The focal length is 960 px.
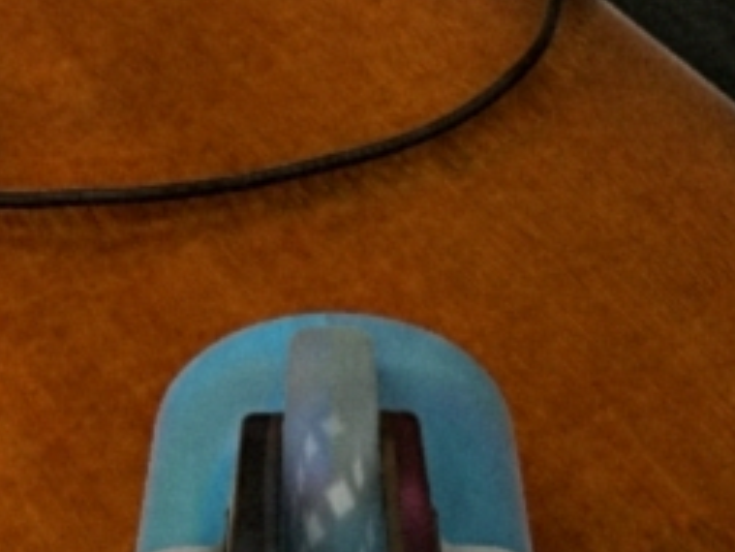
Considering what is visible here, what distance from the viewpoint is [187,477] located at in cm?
16.9

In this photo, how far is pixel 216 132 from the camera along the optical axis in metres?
0.325

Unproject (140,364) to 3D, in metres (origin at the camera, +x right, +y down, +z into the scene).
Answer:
(-0.066, 0.026, 0.275)

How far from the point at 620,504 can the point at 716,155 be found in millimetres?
149

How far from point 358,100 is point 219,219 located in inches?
2.73

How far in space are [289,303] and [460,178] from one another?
2.93 inches

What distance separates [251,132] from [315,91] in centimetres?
2.9

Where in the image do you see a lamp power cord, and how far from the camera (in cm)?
(451, 120), 32.1 cm

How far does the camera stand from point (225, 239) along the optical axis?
30.0 cm

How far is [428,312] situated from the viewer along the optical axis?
29.0 cm

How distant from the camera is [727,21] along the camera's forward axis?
101.0 cm

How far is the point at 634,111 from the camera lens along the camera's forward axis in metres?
0.353

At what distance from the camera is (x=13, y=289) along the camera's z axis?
28.8 cm

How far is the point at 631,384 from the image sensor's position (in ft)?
0.916

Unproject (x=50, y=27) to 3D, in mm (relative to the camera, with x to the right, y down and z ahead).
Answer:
(-115, -90, 349)
